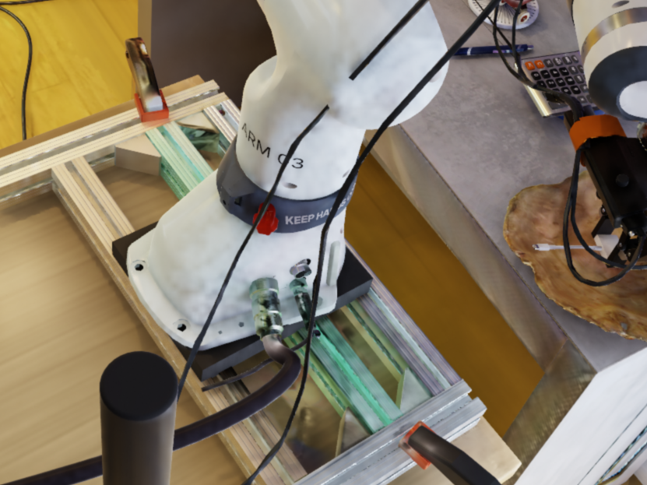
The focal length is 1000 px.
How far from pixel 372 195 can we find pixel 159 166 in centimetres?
113.2

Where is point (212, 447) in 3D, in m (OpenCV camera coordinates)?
(-0.105, 0.194, 0.951)

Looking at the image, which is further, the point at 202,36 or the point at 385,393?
the point at 202,36

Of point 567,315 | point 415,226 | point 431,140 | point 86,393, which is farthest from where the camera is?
point 415,226

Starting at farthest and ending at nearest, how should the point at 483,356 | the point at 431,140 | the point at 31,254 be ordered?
the point at 483,356 > the point at 431,140 > the point at 31,254

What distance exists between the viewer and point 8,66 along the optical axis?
228.0cm

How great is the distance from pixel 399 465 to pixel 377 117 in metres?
0.371

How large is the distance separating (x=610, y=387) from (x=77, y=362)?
2.028 ft

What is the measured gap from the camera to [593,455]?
149.5cm

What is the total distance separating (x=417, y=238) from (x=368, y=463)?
4.091ft

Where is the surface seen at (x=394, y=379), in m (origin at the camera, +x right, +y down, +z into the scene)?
(0.072, 0.140, 1.027)

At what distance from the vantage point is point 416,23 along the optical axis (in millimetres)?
687

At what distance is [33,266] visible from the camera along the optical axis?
3.395 ft

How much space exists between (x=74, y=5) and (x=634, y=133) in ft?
5.131

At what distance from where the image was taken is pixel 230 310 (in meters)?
0.950

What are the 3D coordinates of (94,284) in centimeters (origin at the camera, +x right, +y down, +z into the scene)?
(-23.7, 4.4, 103.4)

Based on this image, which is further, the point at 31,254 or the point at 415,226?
the point at 415,226

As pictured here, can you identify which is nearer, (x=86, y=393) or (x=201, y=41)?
(x=86, y=393)

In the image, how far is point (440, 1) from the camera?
4.713 feet

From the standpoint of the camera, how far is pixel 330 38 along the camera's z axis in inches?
27.10

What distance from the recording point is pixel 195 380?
948 mm

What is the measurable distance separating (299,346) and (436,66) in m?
0.395

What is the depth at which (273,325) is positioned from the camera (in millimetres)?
911
